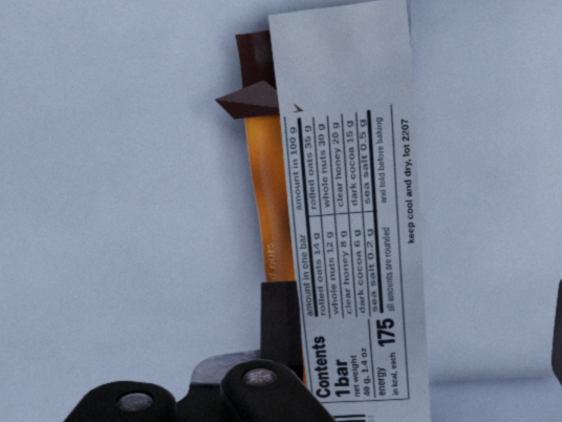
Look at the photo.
Point (37, 45) is at a depth of 19.6 centimeters.
For point (535, 38) versus point (403, 142), closer to the camera is point (403, 142).
The picture puts point (224, 97) at a depth of 18.7 centimeters.
Of point (544, 21) and point (352, 121), the shallower in depth is point (352, 121).
Taking depth into account, point (447, 135) and point (544, 21) are 4.4 centimeters apart.
